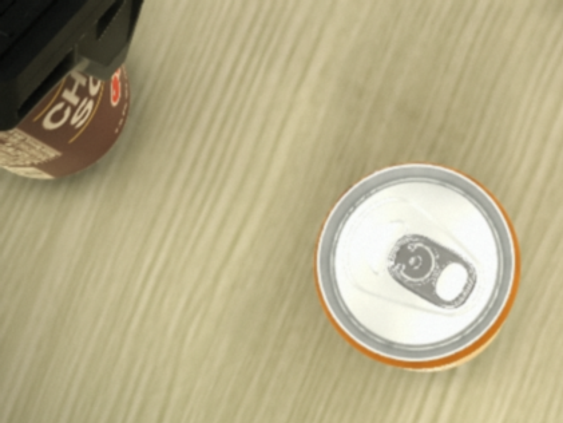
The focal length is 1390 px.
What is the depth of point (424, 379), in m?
0.478
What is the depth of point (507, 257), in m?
0.380
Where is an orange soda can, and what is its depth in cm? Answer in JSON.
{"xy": [395, 268], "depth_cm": 37.8}
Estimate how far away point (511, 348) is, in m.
0.478
